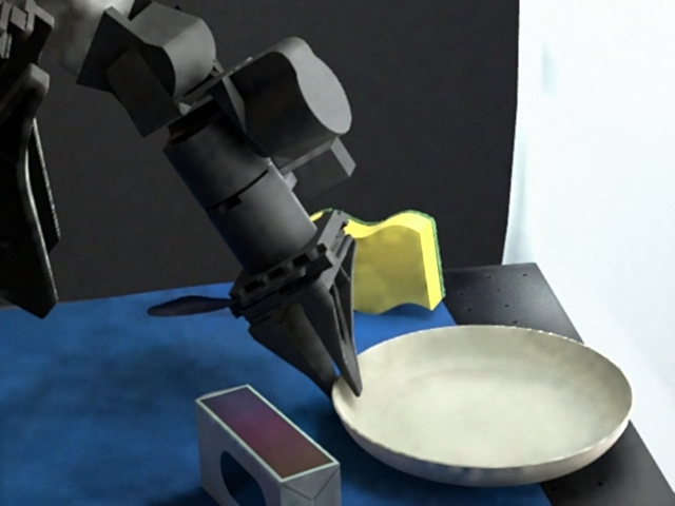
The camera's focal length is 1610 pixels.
Find the real distance, not the image one, between the spot at 439,361 and the spot at 364,485.
16.3 cm
Find the distance between the white plate at 565,422 and the camera.
106.8 cm
depth of the spot at 31,369
117.4 cm
What's the depth to the spot at 359,229?
123.3 cm
Checking: how far is the spot at 30,51 from my camera right now?
79.2 cm
Estimate the distance between the camera and the spot at 415,272.
121.2 cm
